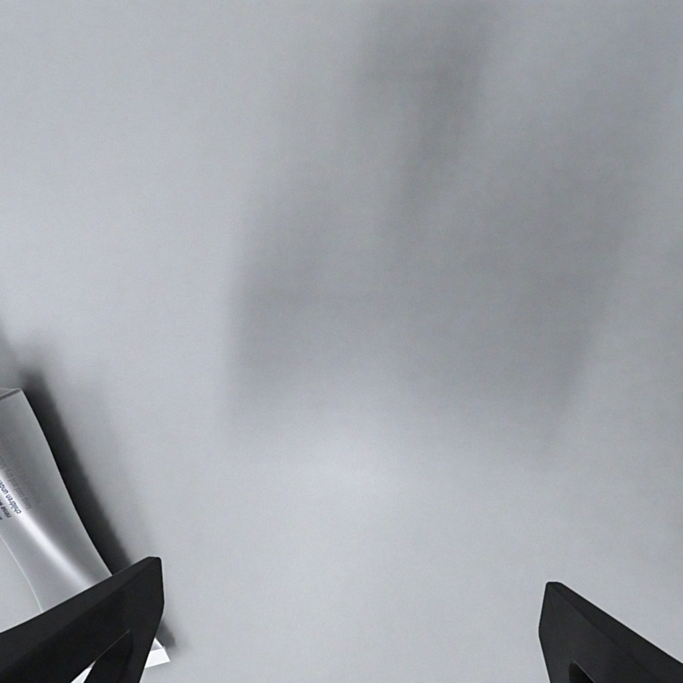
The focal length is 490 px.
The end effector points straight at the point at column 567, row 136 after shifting 79 millimeters to the right and 109 millimeters up.
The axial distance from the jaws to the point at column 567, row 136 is 114 millimeters.
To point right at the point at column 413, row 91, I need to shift 20 millimeters to the right and 126 millimeters up.
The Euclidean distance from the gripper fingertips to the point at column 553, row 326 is 136 millimeters.
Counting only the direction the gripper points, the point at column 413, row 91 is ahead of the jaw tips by 119 millimeters.
